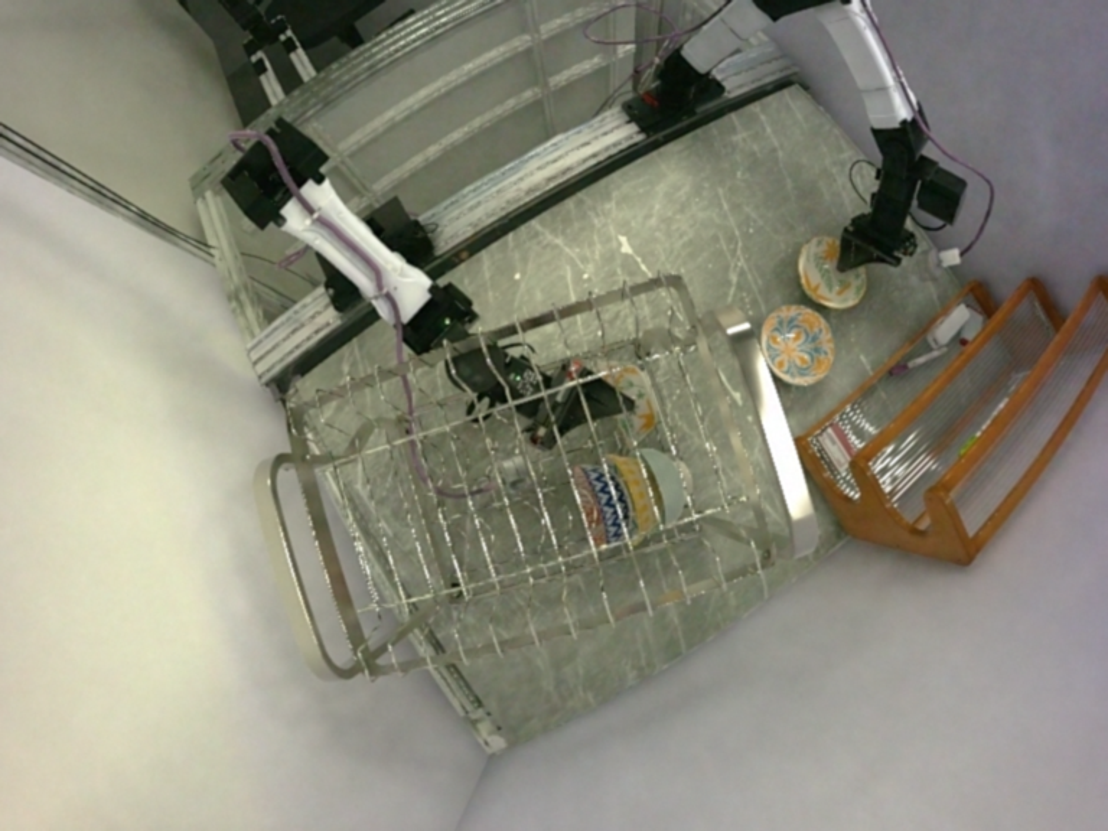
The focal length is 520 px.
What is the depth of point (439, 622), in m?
0.75
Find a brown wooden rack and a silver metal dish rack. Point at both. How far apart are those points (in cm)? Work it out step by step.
Brown wooden rack: at (1049, 388), depth ≈ 42.6 cm
Silver metal dish rack: at (788, 465), depth ≈ 32.7 cm
Gap in the image plane ≈ 45.4 cm
Depth gap = 42.6 − 32.7 = 9.9 cm
Total distance = √(gap in the image plane² + depth gap²) = √(45.4² + 9.9²) = 46.5 cm
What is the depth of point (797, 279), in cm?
75.3
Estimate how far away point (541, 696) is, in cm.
72.2
